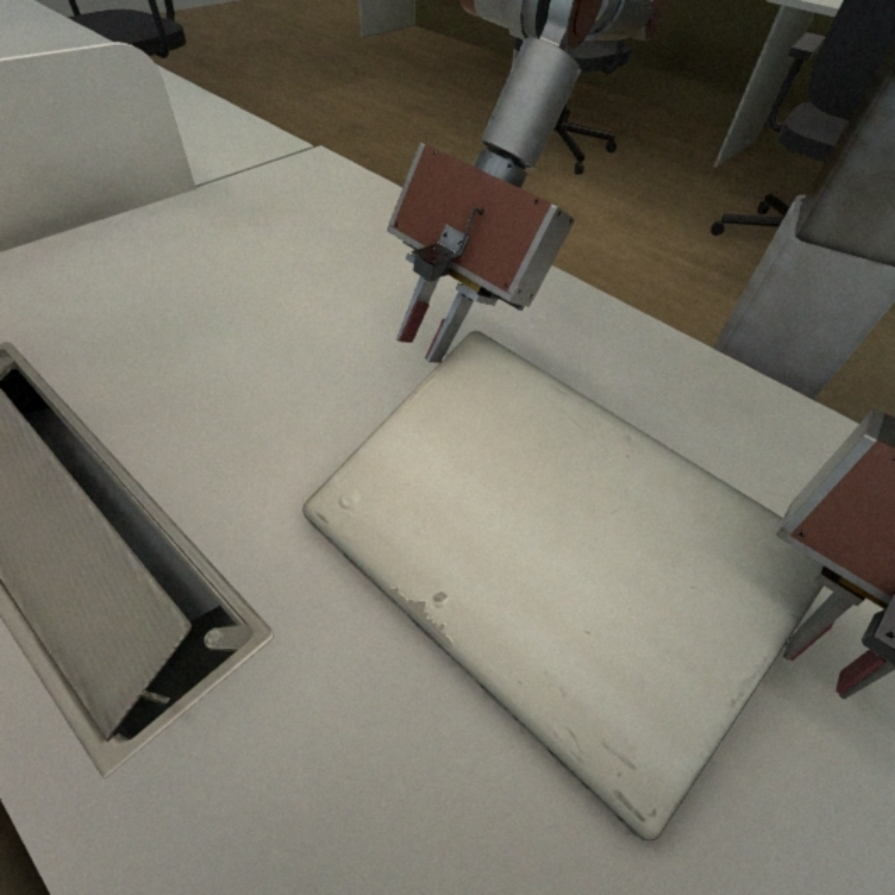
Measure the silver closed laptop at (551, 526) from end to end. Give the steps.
True span ≈ 36.4 cm
Edges: (411, 391), (742, 709)
Apparent span = √((742 - 411)² + (709 - 391)²) = 459 px
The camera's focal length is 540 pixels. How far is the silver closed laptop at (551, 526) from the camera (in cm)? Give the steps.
Distance = focal length × true span / apparent span = 540 × 36.4 / 459 = 42.8 cm
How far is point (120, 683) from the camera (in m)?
0.396
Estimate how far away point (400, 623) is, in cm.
45.4
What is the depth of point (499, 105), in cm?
44.4
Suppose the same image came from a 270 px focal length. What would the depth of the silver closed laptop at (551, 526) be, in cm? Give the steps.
Distance = focal length × true span / apparent span = 270 × 36.4 / 459 = 21.4 cm
